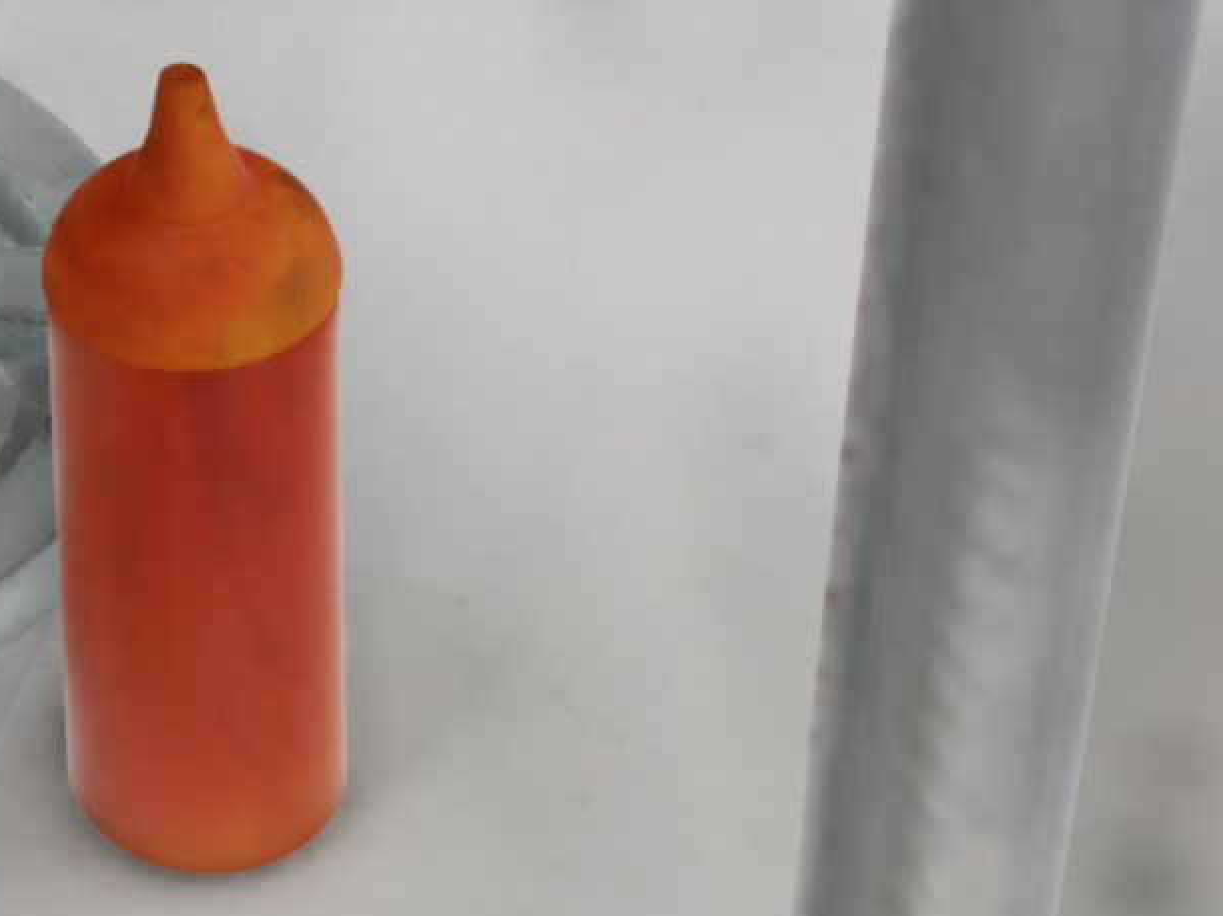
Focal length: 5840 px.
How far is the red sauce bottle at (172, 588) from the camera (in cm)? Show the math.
Actual size ≈ 3.4 cm
Endpoints: (60, 593), (342, 581)
Size in pixels = √((342 - 60)² + (593 - 581)²) = 282 px
Distance from the camera = focal length × actual size / size in pixels = 5840 × 3.4 / 282 = 70.4 cm
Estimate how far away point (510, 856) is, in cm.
73.1
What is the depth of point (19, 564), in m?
0.746
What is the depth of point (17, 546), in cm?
74.9
